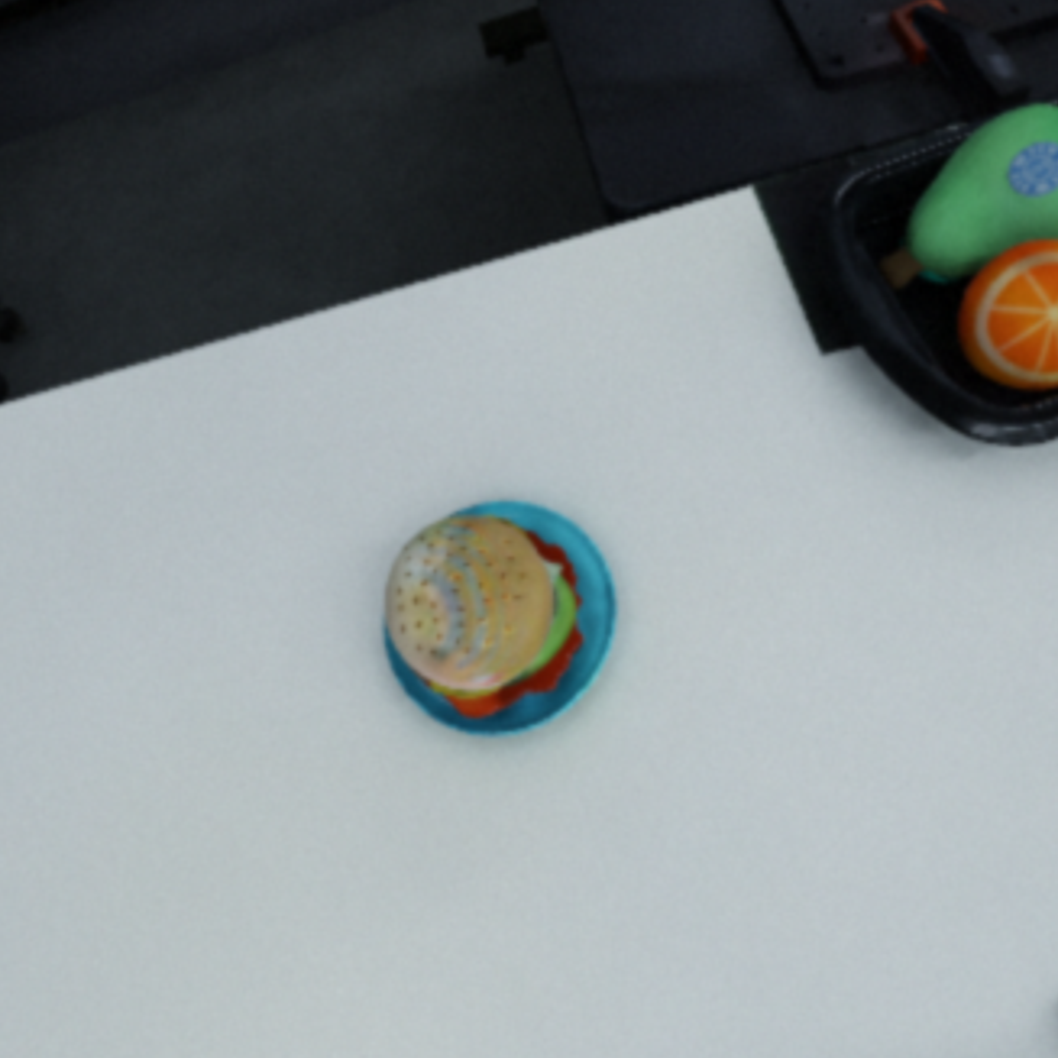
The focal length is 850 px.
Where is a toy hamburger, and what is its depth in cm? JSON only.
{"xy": [486, 593], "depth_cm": 30.2}
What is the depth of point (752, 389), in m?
0.389
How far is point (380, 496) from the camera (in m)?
0.405
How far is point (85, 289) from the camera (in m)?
1.582
